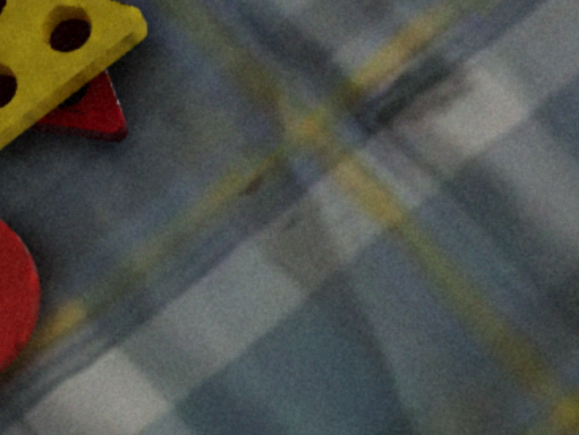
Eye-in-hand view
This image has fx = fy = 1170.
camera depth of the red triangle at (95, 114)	276 millimetres
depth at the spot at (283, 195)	278 millimetres
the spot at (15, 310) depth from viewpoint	264 millimetres
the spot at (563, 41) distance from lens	286 millimetres
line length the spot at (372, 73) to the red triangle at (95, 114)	67 millimetres
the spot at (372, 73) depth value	286 millimetres
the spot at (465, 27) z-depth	288 millimetres
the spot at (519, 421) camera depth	263 millimetres
